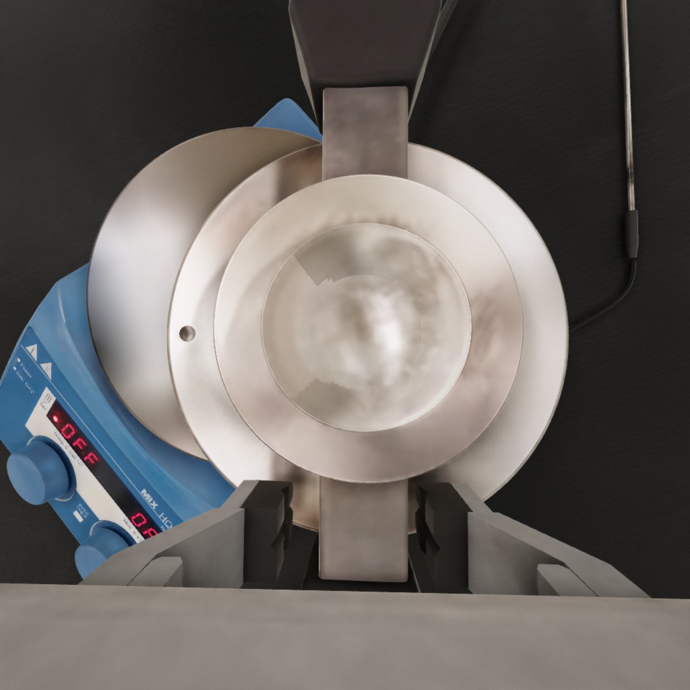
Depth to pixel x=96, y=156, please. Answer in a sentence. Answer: The estimated depth of pixel x=96, y=156 from the camera is 193 millimeters.
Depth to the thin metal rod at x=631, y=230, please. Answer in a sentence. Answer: The estimated depth of the thin metal rod at x=631, y=230 from the camera is 172 millimeters.
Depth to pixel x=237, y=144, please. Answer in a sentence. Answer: The estimated depth of pixel x=237, y=144 from the camera is 104 millimeters.
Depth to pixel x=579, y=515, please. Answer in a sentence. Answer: The estimated depth of pixel x=579, y=515 from the camera is 174 millimeters.
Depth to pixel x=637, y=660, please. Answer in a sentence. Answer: The estimated depth of pixel x=637, y=660 from the camera is 24 millimeters.
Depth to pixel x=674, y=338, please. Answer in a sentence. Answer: The estimated depth of pixel x=674, y=338 from the camera is 175 millimeters.
